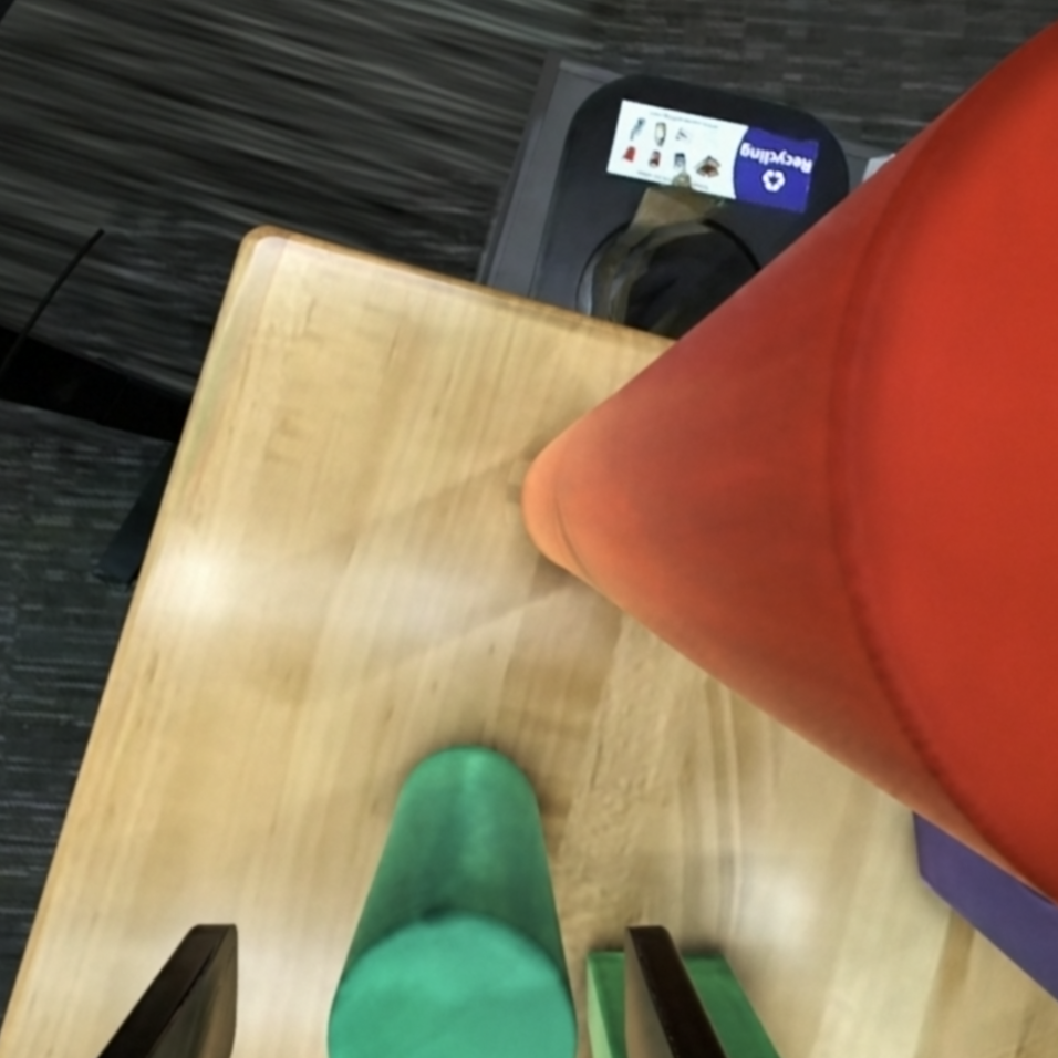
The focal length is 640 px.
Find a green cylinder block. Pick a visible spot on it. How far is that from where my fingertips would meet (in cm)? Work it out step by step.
Where the fingertips would meet: at (432, 953), depth ≈ 11.2 cm
Green cylinder block: at (476, 998), depth ≈ 9.7 cm
Ahead = object depth − fingertip depth = 9.7 − 11.2 = -1.5 cm
Right of the fingertips ≈ 0.8 cm
Down from the fingertips ≈ -0.4 cm
Total distance = √(ahead² + right² + down²) = √((-1.5)² + 0.8² + (-0.4)²) = 1.7 cm
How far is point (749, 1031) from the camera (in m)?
0.144
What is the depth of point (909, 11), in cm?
117.4
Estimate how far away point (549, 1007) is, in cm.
9.7
